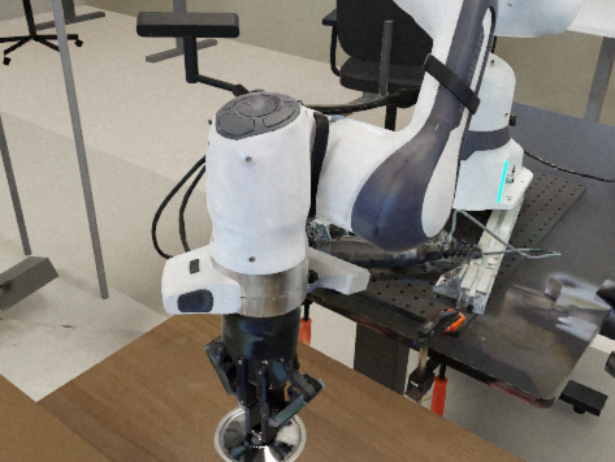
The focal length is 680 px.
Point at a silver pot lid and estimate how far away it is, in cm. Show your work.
Location: (248, 448)
Edges: (214, 435), (304, 447)
Size in pixels = √((304 − 214)² + (447 − 435)²) = 91 px
Real size ≈ 9.6 cm
Depth = focal length × real size / size in pixels = 680 × 9.6 / 91 = 71.7 cm
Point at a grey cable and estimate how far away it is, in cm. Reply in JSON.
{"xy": [551, 254], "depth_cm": 104.2}
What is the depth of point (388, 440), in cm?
90.9
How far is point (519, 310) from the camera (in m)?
1.047
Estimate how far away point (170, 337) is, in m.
1.076
